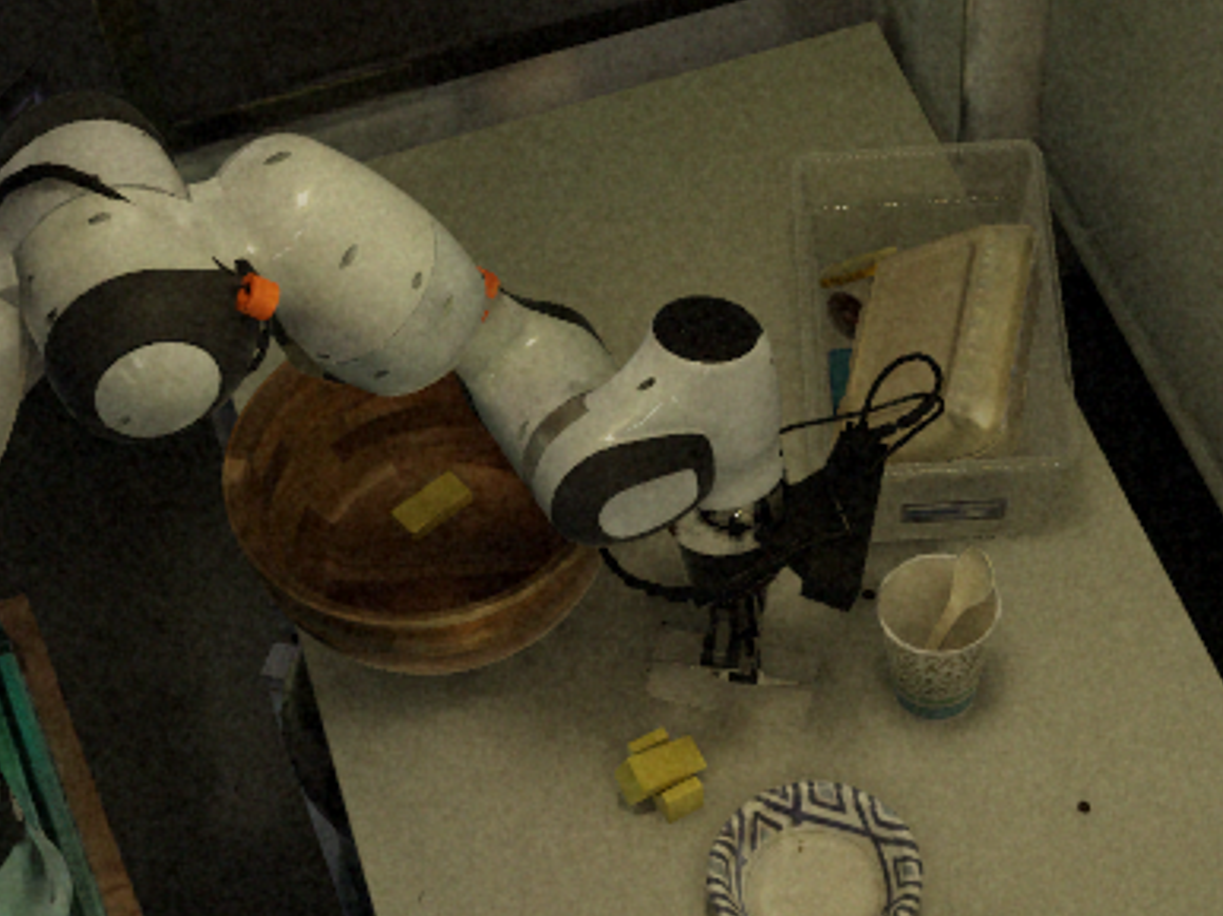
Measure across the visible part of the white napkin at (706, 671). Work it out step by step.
Real size ≈ 13.2 cm
Edges: (643, 659), (814, 693)
Size in pixels = √((814 − 643)² + (693 − 659)²) = 174 px
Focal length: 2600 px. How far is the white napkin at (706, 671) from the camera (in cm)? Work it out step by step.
Depth = focal length × real size / size in pixels = 2600 × 13.2 / 174 = 197.2 cm
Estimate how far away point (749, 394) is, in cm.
166.5
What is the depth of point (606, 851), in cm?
191.1
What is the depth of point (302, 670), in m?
2.418
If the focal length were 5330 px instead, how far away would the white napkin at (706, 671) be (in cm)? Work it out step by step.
Depth = focal length × real size / size in pixels = 5330 × 13.2 / 174 = 404.3 cm
